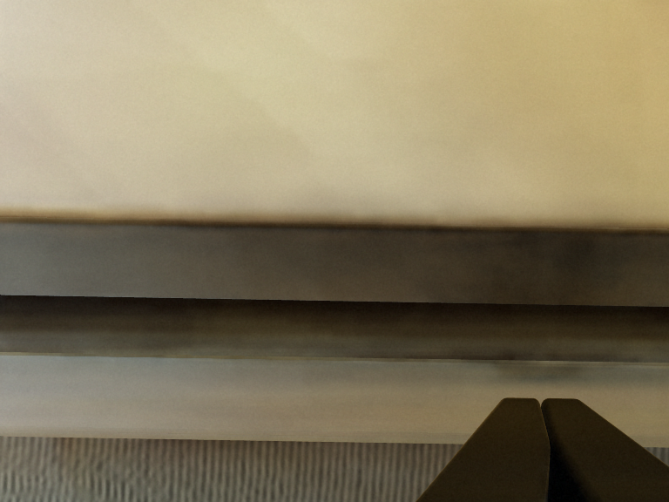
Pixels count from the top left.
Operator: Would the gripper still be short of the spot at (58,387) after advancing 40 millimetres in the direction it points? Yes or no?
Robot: No.
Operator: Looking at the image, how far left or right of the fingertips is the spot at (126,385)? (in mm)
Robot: Left: 51 millimetres.
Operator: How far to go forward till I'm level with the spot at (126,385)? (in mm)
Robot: 15 millimetres.
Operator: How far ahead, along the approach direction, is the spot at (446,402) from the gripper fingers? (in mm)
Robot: 35 millimetres.
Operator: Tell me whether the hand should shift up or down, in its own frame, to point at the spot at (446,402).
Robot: Down.
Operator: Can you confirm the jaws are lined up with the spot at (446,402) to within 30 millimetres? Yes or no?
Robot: Yes.
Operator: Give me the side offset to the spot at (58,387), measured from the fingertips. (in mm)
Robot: Left: 62 millimetres.
